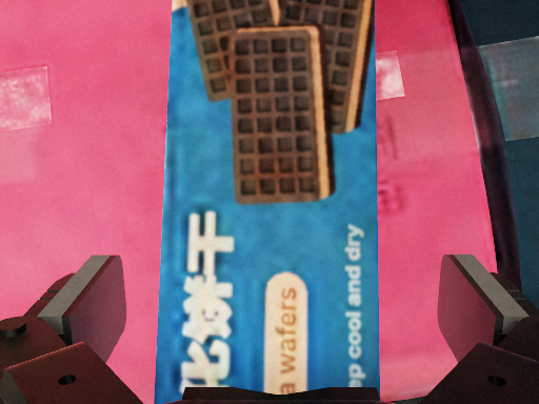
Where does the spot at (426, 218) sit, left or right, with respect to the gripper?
right

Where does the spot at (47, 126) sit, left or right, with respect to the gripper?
left

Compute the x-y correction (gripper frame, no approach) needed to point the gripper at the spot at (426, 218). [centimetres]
right: 6.9 centimetres and down: 1.6 centimetres

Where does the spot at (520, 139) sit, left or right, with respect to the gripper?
right

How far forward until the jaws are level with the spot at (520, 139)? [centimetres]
12.6 centimetres

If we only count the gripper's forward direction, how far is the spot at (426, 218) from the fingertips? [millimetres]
107 millimetres

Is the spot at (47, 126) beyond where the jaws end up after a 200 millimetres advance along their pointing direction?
no

